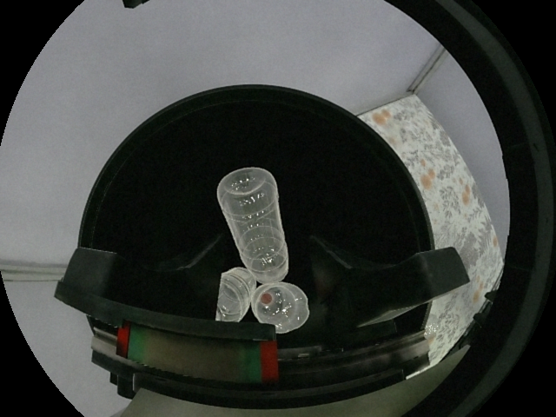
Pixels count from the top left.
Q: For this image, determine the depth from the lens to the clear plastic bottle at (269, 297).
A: Approximately 19.8 cm.
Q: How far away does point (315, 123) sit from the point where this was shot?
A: Approximately 12.8 cm.
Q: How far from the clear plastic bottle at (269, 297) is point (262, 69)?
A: Approximately 29.6 cm.
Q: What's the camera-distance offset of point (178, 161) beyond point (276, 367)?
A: Approximately 12.8 cm.
